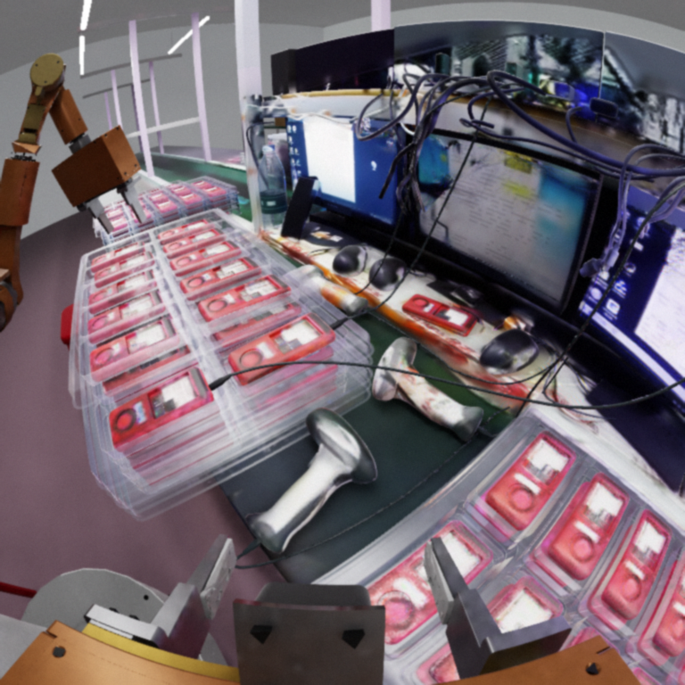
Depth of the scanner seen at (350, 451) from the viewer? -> 30.2 cm
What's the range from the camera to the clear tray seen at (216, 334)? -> 34.5 cm
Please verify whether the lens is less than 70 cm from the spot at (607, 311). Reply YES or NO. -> YES
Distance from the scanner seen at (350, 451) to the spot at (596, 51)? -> 48.0 cm
